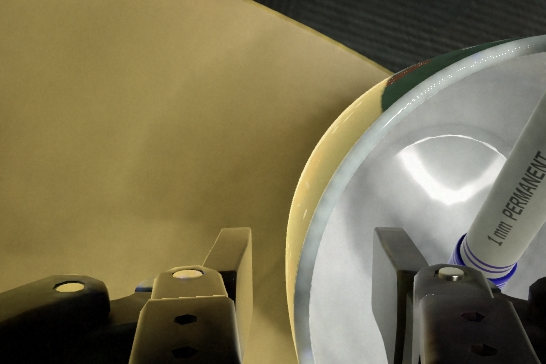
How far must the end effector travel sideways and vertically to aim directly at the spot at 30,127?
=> 95 millimeters left, 30 millimeters up
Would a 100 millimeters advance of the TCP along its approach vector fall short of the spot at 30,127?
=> No
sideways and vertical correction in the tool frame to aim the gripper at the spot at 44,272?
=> 94 millimeters left, 22 millimeters down
